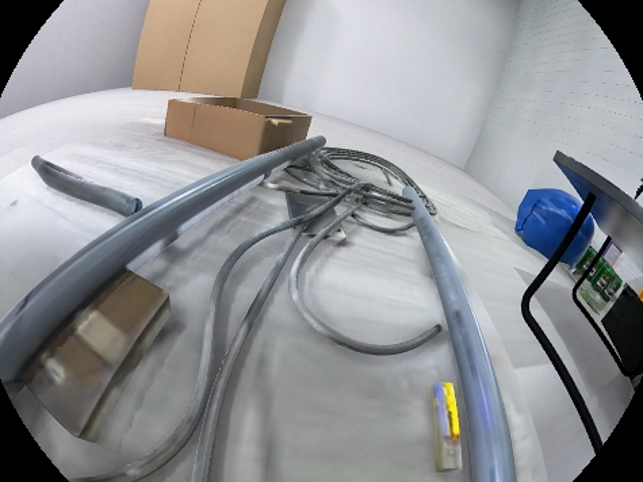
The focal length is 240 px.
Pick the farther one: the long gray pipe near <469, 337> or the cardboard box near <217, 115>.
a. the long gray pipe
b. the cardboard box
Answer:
b
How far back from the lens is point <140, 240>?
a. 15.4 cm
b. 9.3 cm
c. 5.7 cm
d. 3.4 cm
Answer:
a
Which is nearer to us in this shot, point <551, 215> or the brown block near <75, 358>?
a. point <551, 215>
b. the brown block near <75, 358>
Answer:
b
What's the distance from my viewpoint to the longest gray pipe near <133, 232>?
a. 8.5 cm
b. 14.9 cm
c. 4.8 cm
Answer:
b
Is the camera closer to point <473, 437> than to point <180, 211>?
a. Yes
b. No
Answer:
a
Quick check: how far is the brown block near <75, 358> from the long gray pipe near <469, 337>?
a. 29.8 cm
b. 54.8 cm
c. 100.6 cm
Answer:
a
